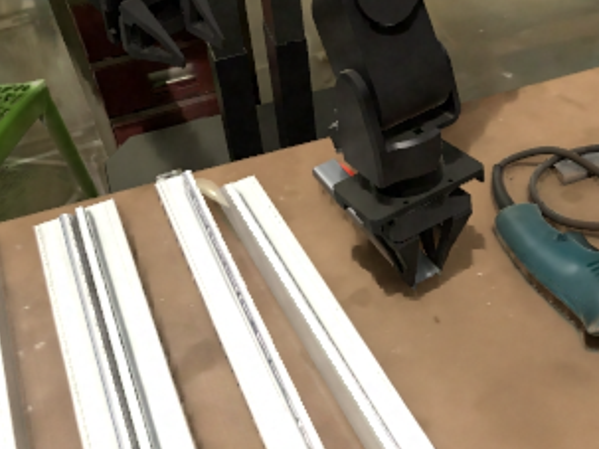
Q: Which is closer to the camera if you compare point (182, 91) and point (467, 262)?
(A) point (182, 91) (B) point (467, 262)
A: (B)
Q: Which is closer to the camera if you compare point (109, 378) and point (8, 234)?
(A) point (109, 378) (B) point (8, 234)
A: (A)
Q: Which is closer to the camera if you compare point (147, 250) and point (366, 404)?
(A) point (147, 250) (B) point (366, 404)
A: (B)
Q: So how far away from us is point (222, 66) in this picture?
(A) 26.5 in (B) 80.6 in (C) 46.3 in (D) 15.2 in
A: (C)
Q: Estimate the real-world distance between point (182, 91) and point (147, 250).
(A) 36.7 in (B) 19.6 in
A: (A)
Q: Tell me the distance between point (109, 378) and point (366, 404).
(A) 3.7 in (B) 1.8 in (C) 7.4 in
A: (C)
